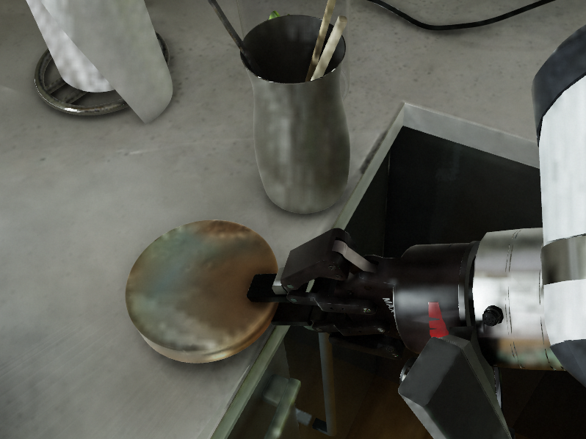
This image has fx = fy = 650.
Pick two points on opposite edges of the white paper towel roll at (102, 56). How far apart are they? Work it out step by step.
True span ≈ 11.0 cm
Opposite edges: (59, 72), (156, 37)
Span in pixels = sqrt((156 - 59)^2 + (72 - 37)^2) = 103 px
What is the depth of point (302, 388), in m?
0.786
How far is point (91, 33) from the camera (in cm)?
59.7
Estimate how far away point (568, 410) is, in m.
1.101
